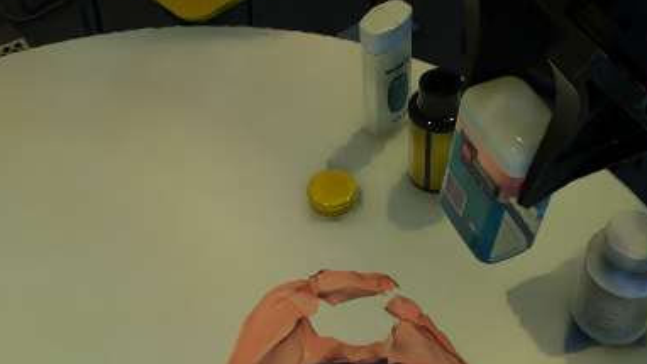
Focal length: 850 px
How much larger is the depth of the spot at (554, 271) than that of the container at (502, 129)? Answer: 215 mm.
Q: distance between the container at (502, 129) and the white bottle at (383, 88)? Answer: 283 mm.
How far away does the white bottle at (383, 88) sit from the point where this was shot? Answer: 699 mm.
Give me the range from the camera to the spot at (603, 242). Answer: 546 mm.
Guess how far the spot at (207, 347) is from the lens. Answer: 619 mm.
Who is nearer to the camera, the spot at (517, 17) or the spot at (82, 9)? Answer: The spot at (517, 17).
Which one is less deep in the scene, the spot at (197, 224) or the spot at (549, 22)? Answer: The spot at (549, 22).
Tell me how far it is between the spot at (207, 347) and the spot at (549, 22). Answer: 337 mm.
